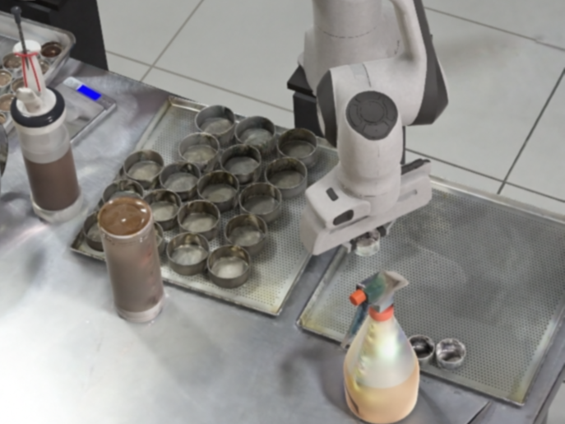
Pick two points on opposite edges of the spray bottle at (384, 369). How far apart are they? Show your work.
True size: about 10.4 cm
Opposite edges: (342, 369), (419, 369)
Apparent size = 419 - 342 = 77 px
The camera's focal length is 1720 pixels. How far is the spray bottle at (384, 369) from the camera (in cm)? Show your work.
Depth = focal length * true size / apparent size = 1720 * 10.4 / 77 = 232.3 cm
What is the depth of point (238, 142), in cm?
273.0
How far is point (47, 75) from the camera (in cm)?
283.4
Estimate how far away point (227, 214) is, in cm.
265.7
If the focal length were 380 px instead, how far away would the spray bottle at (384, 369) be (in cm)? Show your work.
Depth = focal length * true size / apparent size = 380 * 10.4 / 77 = 51.3 cm
